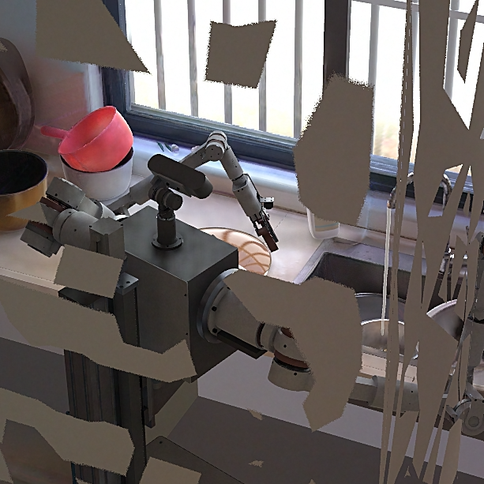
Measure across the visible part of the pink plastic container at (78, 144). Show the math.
Actual size ≈ 21.6 cm
Opposite edges: (59, 153), (131, 130)
Size in the image = sqrt((131 - 59)^2 + (153 - 130)^2) = 76 px
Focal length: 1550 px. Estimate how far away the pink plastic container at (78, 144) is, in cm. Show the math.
Distance from the camera = focal length * actual size / size in the image = 1550 * 21.6 / 76 = 440.5 cm
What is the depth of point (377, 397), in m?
3.215
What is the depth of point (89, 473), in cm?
344.6
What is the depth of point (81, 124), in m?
4.440
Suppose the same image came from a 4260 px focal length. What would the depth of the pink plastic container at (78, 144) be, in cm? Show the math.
Distance from the camera = focal length * actual size / size in the image = 4260 * 21.6 / 76 = 1210.7 cm
